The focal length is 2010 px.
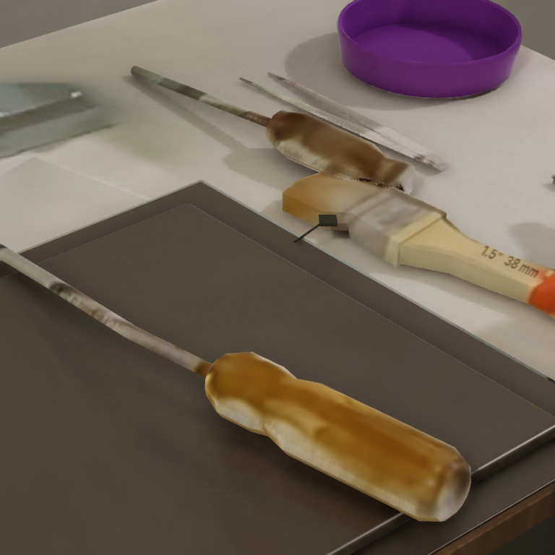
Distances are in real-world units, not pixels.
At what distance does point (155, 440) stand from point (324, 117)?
303 mm

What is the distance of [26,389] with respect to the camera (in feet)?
2.455

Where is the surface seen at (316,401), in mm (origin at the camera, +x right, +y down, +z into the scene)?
(13, 43, 703)

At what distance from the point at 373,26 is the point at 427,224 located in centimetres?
22.6

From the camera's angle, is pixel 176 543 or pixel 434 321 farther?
pixel 434 321

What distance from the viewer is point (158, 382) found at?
75.5 centimetres

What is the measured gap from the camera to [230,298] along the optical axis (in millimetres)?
808

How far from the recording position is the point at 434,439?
2.266 ft

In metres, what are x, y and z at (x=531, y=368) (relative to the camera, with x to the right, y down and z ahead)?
(0.099, 0.035, 0.784)

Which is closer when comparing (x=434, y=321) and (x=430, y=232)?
(x=434, y=321)

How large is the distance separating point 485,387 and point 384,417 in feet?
0.248

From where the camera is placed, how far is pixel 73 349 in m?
0.773

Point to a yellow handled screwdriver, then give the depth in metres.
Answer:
(391, 457), 0.684 metres

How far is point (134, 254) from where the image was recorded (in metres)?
0.836

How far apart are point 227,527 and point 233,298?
0.484 feet

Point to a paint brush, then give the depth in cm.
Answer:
[431, 246], 86.5 cm

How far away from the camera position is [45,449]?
717 millimetres

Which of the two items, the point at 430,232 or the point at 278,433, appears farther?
the point at 430,232

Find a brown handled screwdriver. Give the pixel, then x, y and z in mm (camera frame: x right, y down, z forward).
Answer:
(329, 147), at (24, -60, 923)

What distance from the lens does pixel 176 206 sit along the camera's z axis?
882 mm
